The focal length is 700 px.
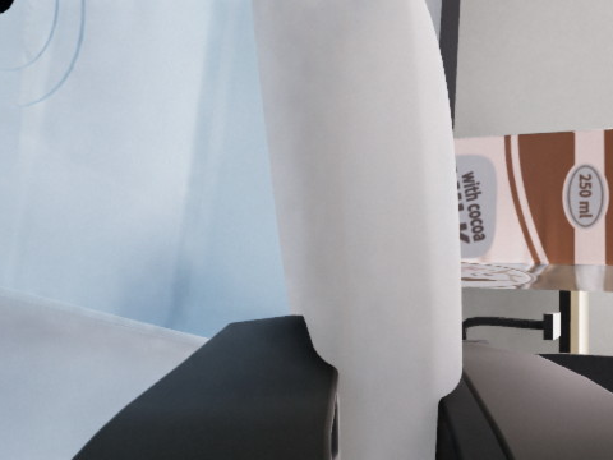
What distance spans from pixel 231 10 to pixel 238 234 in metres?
0.082

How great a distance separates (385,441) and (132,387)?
0.067 m

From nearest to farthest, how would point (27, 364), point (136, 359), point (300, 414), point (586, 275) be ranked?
point (300, 414), point (27, 364), point (136, 359), point (586, 275)

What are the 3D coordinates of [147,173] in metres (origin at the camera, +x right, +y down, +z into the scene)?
(-0.047, -0.017, 0.211)

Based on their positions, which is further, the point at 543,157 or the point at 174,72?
the point at 174,72

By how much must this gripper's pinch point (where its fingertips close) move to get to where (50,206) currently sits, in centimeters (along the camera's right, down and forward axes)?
(-7.1, -2.8, 9.5)

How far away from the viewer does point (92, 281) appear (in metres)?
0.189

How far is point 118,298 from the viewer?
19.8 cm

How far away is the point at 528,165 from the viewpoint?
20.0 cm

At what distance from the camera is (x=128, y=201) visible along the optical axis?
20.3cm

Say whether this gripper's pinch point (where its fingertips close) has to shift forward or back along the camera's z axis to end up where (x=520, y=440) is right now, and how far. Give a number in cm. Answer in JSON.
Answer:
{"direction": "back", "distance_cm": 3.1}

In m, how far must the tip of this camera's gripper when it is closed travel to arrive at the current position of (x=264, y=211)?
0.150

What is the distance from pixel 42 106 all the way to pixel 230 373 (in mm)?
136

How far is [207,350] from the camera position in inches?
2.57

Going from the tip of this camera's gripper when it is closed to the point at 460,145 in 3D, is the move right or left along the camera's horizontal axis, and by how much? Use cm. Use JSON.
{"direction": "right", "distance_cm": 3.8}

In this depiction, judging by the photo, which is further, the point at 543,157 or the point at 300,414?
the point at 543,157

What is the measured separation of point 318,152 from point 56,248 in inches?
5.46

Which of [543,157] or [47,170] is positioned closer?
[47,170]

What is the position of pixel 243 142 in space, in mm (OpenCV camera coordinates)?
(-21, -29, 235)

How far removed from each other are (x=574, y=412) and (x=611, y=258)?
0.472 ft

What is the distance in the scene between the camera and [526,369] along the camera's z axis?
0.215 feet

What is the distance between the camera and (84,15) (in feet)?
0.617

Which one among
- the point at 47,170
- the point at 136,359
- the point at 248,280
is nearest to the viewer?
the point at 136,359

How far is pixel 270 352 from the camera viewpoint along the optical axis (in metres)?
0.065

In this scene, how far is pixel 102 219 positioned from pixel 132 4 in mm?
64

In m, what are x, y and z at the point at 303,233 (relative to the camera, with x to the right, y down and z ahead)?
(0.000, 0.000, 0.061)

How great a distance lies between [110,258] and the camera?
19.5 centimetres
